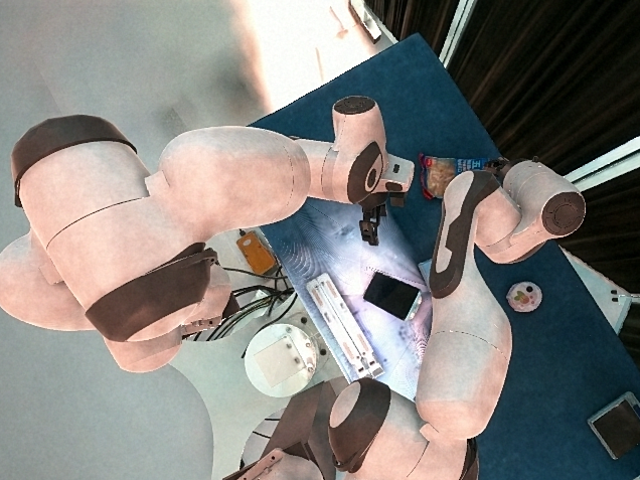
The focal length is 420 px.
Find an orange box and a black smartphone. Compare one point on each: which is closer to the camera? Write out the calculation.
Orange box: at (264, 265), depth ~ 175.4 cm
Black smartphone: at (384, 291), depth ~ 95.3 cm
Comparison: 95.3 < 175.4
Answer: black smartphone
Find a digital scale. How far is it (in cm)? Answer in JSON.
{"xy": [634, 423], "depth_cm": 96.9}
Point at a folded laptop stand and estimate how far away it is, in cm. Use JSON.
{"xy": [367, 360], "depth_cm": 99.0}
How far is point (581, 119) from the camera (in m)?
1.04
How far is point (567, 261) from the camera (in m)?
1.02
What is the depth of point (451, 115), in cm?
106.5
